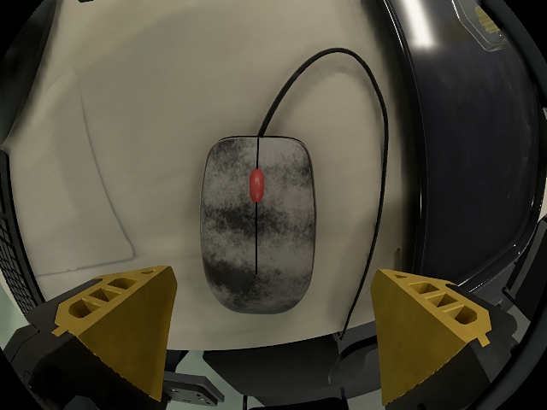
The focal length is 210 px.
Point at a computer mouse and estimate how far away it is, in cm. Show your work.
Location: (275, 233)
Edge pixels: (199, 225), (317, 225)
Size in the image = 317 − 199 = 118 px
Real size ≈ 5.2 cm
Depth = focal length × real size / size in the image = 210 × 5.2 / 118 = 9.3 cm
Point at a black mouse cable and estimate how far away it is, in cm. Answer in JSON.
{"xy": [279, 97], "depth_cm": 8.9}
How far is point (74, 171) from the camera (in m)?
0.107
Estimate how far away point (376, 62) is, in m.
0.092
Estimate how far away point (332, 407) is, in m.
0.557
